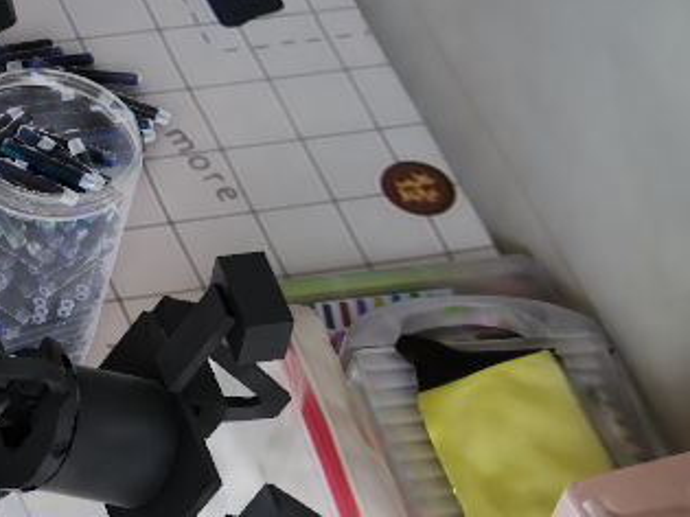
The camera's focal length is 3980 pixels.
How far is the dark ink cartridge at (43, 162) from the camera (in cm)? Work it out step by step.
Physical size: about 5.1 cm
Edges: (2, 144), (95, 185)
Apparent size = sqrt((95 - 2)^2 + (185 - 144)^2) = 102 px
Depth = focal length * physical size / apparent size = 3980 * 5.1 / 102 = 199.0 cm
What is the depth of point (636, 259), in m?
2.059
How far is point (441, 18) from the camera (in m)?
2.225
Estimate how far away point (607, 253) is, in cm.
208.6
